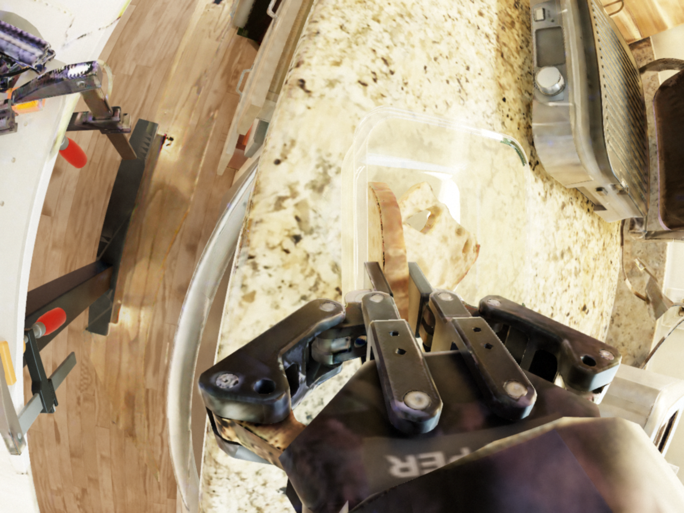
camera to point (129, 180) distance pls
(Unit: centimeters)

85 centimeters from the camera.

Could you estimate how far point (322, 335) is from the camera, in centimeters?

Roughly 11 centimeters from the viewpoint.

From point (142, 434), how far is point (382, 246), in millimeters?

Somewhere around 1281 millimeters.

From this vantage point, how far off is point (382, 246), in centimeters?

15 centimeters, roughly.

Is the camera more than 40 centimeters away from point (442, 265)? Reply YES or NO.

NO

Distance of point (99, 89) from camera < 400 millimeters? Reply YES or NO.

YES

